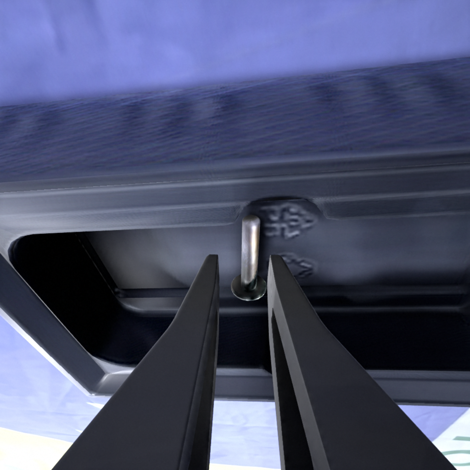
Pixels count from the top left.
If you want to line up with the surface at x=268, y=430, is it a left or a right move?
right
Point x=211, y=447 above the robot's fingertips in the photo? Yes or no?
no
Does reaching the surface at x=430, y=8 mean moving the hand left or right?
right
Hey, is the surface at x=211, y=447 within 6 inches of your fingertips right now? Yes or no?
no
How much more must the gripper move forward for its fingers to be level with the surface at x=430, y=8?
approx. 1 centimeter
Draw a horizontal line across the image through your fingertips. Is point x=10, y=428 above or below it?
below
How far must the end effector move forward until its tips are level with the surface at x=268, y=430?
approx. 2 centimeters
